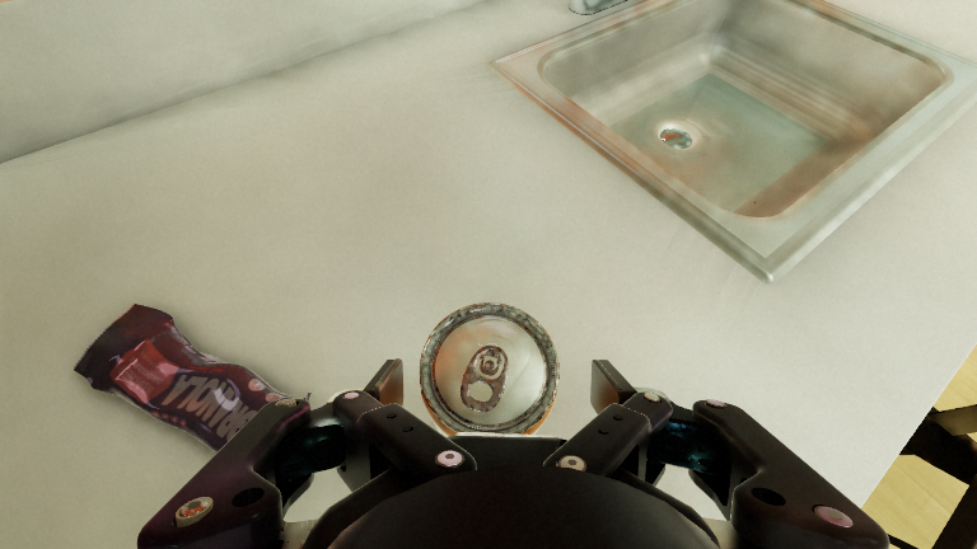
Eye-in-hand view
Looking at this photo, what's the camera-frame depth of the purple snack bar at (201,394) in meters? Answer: 0.222
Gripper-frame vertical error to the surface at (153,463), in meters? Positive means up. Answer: -0.065
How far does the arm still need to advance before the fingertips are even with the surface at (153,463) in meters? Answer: 0.025
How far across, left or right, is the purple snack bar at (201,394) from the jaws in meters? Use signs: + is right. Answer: -0.173
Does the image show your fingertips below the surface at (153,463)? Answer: no
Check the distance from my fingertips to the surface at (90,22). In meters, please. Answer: 0.444
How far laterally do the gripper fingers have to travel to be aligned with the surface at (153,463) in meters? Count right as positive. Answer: -0.197
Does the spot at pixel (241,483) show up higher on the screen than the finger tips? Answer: no
